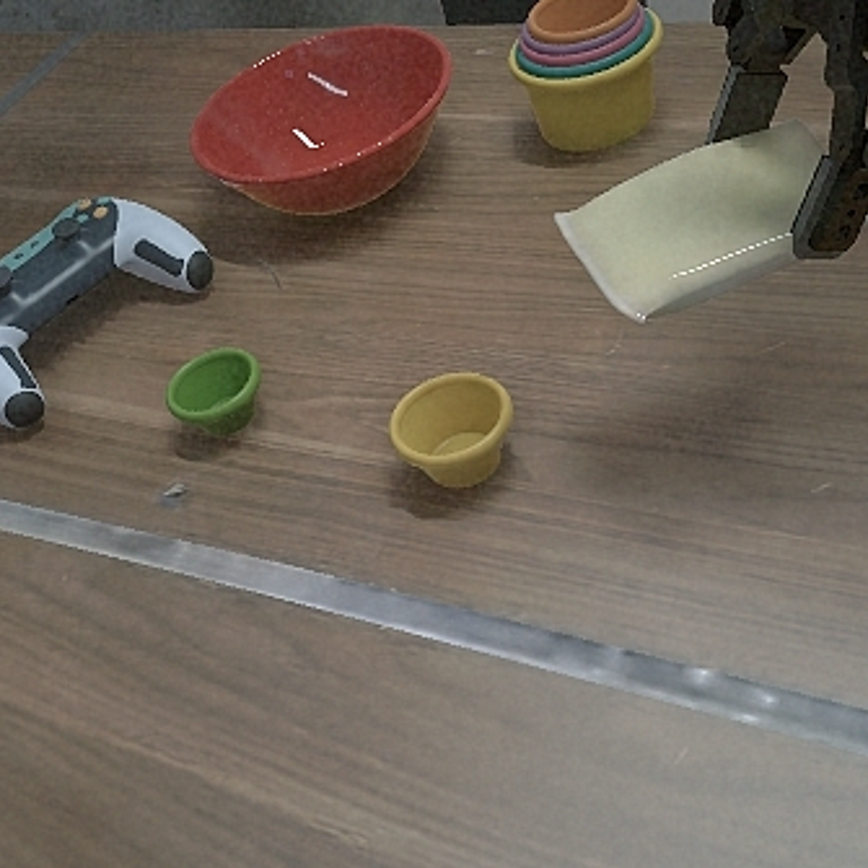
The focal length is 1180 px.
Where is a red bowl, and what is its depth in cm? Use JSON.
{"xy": [348, 97], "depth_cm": 75.9}
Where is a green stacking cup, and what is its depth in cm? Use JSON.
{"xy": [226, 408], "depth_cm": 57.6}
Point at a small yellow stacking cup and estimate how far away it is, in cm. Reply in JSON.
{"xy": [452, 426], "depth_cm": 55.0}
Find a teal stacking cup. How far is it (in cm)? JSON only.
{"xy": [646, 37], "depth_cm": 64.3}
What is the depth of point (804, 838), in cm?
38.6
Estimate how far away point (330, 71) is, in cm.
75.6
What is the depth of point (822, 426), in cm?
49.9
